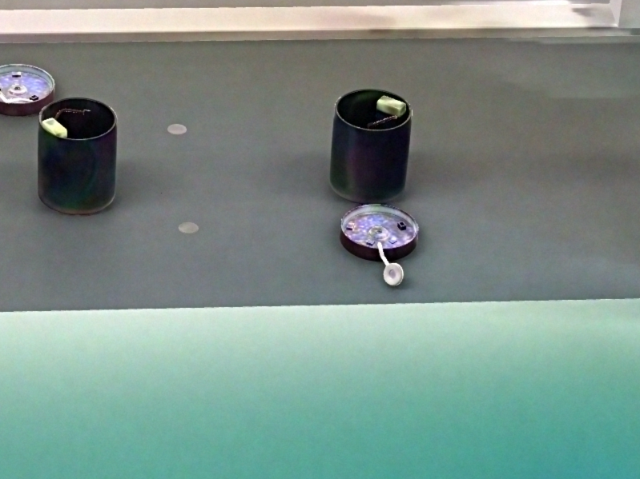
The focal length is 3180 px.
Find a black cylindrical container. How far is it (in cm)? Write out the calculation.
Location: (361, 141)
Opposite edges: (331, 143), (409, 149)
Span in pixels = sqrt((409 - 331)^2 + (149 - 143)^2) = 78 px
Actual span ≈ 6.1 cm
Distance from the camera = focal length * actual span / span in pixels = 3180 * 6.1 / 78 = 248.7 cm
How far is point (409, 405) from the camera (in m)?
2.299
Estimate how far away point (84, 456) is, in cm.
223.6
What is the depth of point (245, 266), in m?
2.443
